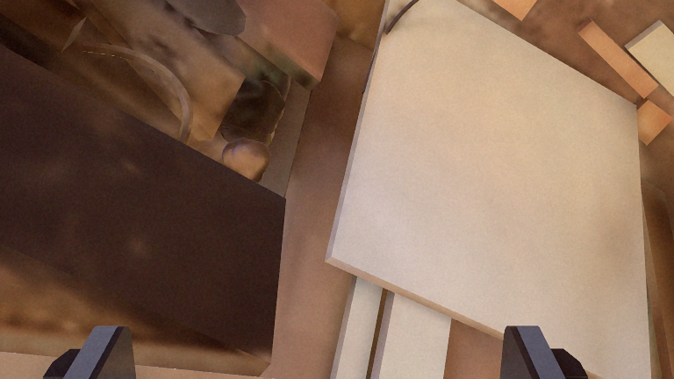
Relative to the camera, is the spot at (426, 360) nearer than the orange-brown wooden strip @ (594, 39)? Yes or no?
yes
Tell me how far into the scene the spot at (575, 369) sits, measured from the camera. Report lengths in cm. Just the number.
14.8
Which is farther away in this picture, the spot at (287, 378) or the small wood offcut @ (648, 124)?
small wood offcut @ (648, 124)
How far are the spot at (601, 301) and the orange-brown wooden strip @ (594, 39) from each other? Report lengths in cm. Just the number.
37.8
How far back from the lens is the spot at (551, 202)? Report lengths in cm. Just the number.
88.6
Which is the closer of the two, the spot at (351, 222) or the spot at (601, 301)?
spot at (351, 222)
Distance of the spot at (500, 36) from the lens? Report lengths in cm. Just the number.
98.4
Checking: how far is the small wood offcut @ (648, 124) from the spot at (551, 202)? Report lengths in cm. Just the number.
30.6
